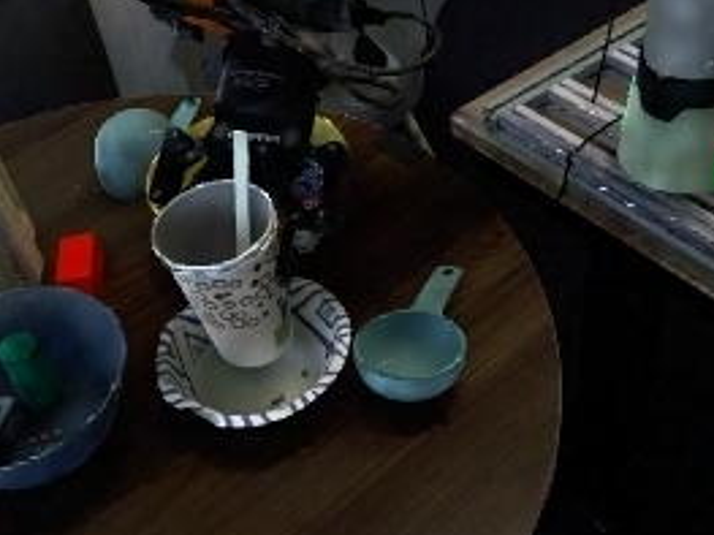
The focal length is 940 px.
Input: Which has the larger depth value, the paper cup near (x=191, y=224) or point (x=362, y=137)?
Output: point (x=362, y=137)
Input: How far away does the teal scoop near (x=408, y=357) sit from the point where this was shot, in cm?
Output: 71.6 cm
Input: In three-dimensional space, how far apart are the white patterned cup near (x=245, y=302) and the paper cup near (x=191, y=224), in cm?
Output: 7.9 cm
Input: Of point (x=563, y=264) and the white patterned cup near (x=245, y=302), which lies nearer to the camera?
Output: the white patterned cup near (x=245, y=302)
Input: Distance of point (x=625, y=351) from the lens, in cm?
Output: 131.2 cm
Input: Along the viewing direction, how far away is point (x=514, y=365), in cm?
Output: 70.3 cm
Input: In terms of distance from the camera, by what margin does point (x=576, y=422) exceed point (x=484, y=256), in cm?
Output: 73.4 cm
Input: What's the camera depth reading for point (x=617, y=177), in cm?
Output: 115.4 cm
